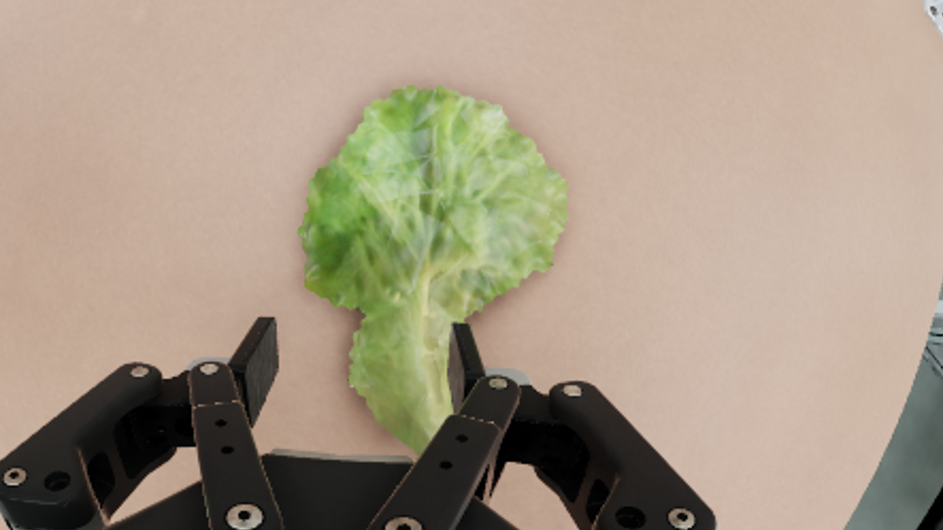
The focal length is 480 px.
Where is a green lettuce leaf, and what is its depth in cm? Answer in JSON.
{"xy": [426, 250], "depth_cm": 20.9}
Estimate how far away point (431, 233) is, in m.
0.209
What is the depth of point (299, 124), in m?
0.229
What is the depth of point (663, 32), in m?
0.234
